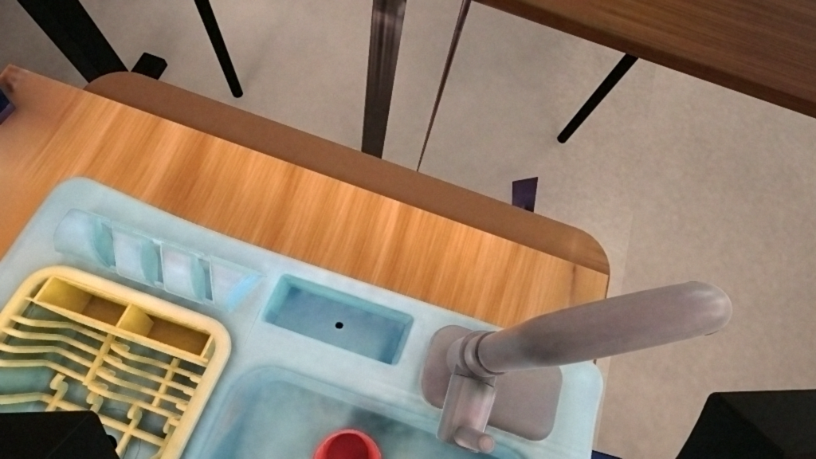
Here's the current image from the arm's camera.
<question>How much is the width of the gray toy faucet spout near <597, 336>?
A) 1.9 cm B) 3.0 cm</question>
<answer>A</answer>
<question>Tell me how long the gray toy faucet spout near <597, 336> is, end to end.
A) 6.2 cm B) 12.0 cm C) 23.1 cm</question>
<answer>B</answer>
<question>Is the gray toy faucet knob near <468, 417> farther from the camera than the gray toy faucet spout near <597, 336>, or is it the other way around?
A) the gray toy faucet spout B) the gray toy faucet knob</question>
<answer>B</answer>
